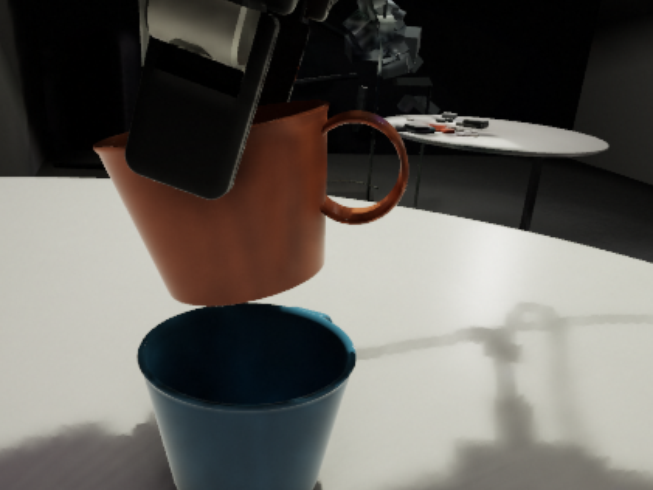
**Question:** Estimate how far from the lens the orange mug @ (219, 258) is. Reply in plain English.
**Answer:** 14.1 centimeters from the camera.

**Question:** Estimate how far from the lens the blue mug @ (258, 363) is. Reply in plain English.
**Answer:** 19.4 centimeters from the camera.

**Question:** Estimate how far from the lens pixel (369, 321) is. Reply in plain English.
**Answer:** 28.0 centimeters from the camera.

